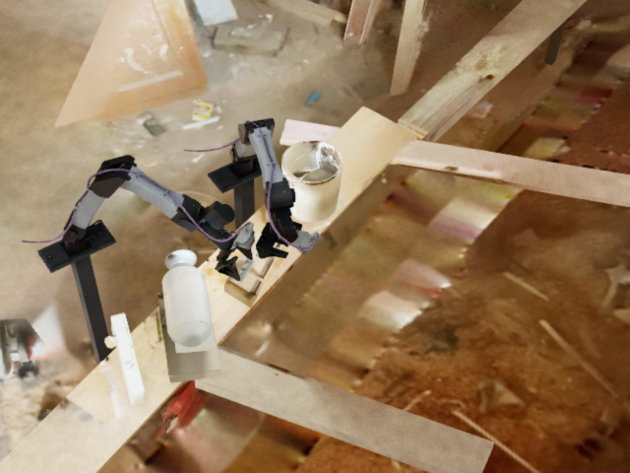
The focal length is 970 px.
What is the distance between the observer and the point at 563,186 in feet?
10.91

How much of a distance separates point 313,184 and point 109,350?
3.442 ft

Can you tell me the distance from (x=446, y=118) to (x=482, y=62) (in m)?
0.37

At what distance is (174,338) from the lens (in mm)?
2637

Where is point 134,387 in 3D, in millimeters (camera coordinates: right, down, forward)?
(-498, 416, 2669)

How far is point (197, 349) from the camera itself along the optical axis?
2766 millimetres

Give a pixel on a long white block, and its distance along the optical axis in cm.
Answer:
(134,384), 267.5 cm

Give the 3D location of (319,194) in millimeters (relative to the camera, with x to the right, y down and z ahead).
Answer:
(14, -132, 3060)

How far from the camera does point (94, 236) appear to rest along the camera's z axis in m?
3.06

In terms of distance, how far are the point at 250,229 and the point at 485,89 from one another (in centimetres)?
135.6

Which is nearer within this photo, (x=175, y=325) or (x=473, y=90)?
(x=175, y=325)

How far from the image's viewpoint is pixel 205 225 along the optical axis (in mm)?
2832

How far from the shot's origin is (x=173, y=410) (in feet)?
11.34

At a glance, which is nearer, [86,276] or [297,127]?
[86,276]

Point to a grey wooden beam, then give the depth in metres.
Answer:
[425, 126], 3.528 metres

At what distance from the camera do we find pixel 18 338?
3.63m

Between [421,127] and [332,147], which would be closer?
[332,147]

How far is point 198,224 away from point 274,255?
265 millimetres

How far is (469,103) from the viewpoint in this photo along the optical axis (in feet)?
11.97
